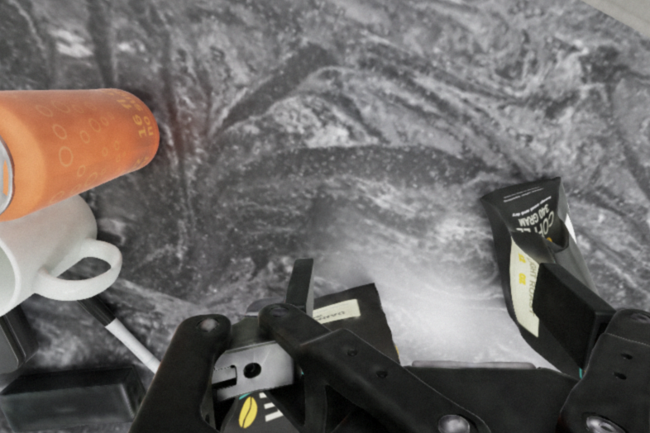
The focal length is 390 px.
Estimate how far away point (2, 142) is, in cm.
17.5
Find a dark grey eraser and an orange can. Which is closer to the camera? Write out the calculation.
Dark grey eraser: pixel (21, 410), depth ≈ 38.1 cm
Orange can: pixel (2, 141), depth ≈ 17.5 cm
Compare the depths: 17.5 < 38.1
Closer to the camera: orange can
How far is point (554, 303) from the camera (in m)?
0.140
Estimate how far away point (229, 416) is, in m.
0.105
